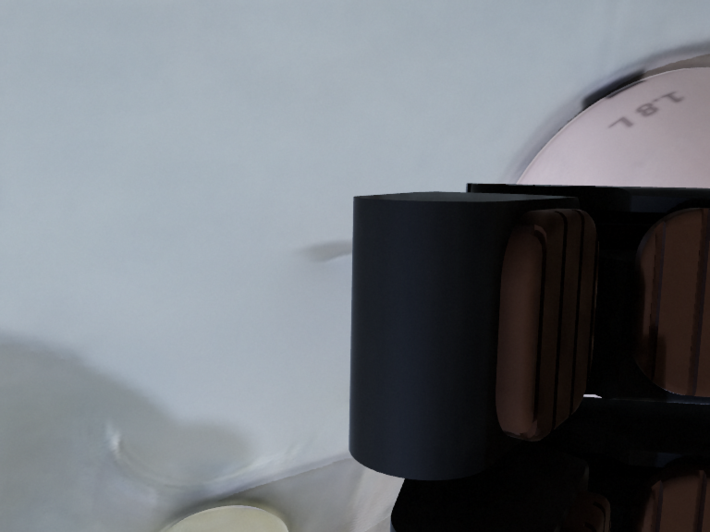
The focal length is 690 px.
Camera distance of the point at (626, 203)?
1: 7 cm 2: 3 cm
1
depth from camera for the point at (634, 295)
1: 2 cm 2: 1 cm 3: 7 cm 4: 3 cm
3
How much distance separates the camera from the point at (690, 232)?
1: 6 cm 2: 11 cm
1
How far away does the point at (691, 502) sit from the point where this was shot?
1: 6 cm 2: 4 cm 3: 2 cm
1
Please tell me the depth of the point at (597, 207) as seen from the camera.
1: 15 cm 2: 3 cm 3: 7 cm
3
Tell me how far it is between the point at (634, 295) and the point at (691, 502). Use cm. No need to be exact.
2 cm.
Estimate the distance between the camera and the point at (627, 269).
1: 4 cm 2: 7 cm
2
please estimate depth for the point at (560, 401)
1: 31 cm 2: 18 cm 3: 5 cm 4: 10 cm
3
